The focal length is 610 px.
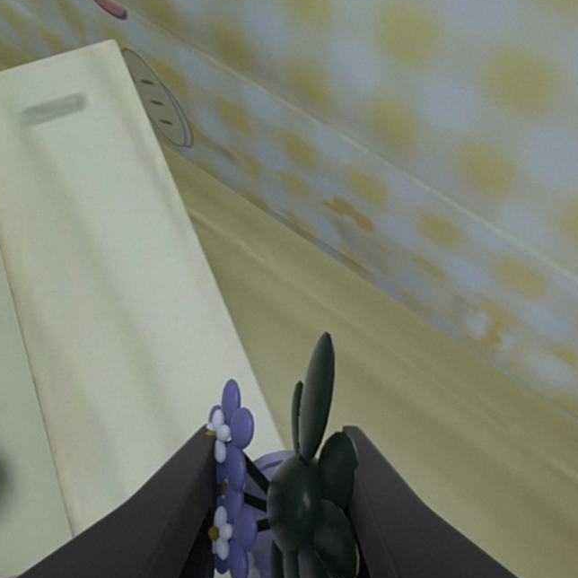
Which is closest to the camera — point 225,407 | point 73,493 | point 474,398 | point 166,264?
point 225,407

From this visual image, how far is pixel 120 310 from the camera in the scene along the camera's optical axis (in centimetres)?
20.4

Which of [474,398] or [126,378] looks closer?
[126,378]

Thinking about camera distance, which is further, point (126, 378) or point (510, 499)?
point (510, 499)

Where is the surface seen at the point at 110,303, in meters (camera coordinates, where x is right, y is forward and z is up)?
(-0.059, 0.205, -0.005)

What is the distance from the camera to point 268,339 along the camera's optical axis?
0.375m

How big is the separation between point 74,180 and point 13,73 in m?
0.062

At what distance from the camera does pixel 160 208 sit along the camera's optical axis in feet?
0.722

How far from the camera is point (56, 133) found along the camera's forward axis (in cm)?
23.5

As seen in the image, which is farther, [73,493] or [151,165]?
[151,165]

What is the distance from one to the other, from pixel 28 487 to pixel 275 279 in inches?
7.82

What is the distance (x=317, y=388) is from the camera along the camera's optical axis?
9.5cm

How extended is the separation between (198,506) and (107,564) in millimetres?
26

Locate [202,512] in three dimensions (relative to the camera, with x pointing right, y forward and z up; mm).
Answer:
(-13, 93, -34)

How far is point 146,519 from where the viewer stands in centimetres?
7.4

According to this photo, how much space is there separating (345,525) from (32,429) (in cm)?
19.1

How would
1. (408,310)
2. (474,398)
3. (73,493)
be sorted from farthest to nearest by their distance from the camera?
1. (408,310)
2. (474,398)
3. (73,493)

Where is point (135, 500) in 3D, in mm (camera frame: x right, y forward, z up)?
(-20, 79, -27)

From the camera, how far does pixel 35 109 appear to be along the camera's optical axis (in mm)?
240

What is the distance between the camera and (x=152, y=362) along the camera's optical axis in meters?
0.196

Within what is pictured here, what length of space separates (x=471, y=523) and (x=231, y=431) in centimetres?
27.0

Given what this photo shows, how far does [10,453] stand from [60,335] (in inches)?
2.86

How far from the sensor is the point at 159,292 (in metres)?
0.206
